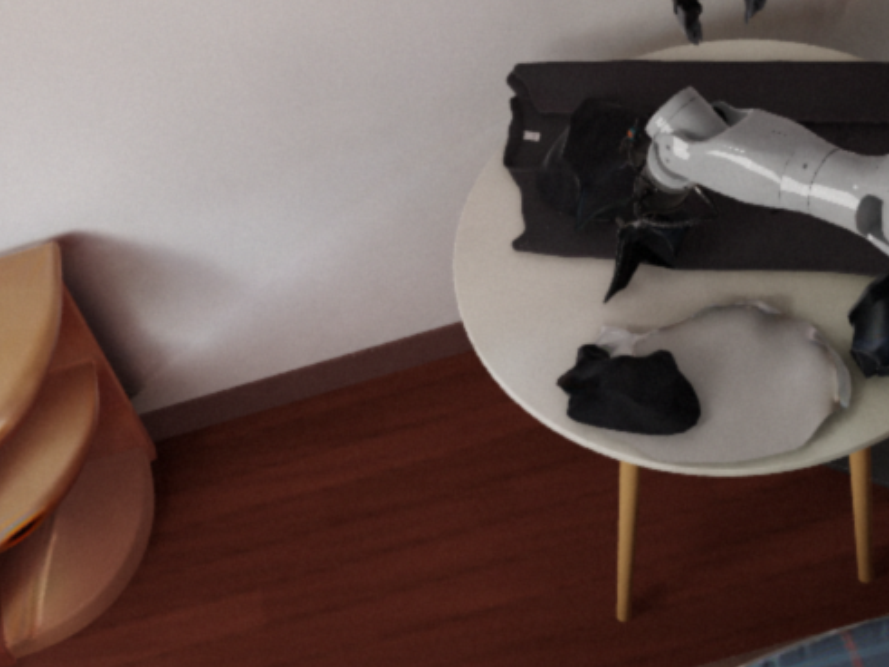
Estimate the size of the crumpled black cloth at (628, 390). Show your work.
Real size ≈ 19.6 cm
Endpoints: (556, 385), (697, 395)
Size in the image = √((697 − 556)² + (395 − 385)²) = 141 px
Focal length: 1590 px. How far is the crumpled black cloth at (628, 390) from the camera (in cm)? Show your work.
Distance = focal length × real size / size in the image = 1590 × 19.6 / 141 = 221.0 cm
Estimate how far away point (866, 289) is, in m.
2.18
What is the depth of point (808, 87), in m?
2.46
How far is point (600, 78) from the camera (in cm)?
254.7
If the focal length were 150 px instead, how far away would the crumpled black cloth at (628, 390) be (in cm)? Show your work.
Distance = focal length × real size / size in the image = 150 × 19.6 / 141 = 20.9 cm
